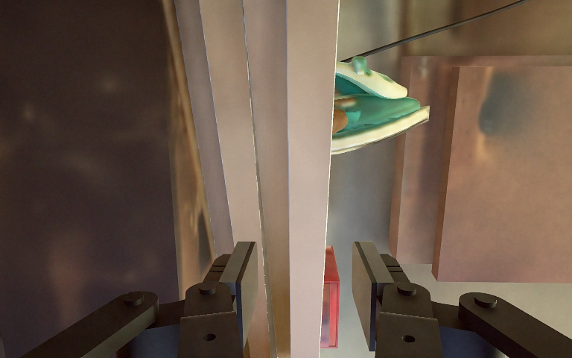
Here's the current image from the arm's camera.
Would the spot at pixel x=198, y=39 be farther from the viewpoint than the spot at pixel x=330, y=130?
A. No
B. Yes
B
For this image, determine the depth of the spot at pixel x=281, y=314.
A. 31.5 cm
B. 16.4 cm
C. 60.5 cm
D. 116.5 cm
A
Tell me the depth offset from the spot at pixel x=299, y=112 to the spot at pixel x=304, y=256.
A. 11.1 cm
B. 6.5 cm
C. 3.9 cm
C
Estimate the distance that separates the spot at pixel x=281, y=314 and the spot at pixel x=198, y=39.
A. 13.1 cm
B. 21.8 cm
B
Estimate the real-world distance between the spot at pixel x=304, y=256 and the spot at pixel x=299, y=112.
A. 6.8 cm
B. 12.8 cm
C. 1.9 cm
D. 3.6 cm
A
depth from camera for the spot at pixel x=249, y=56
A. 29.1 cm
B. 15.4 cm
B
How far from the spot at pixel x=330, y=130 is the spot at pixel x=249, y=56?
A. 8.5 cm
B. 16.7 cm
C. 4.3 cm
C
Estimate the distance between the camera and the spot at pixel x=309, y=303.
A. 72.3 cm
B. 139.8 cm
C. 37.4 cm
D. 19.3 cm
D
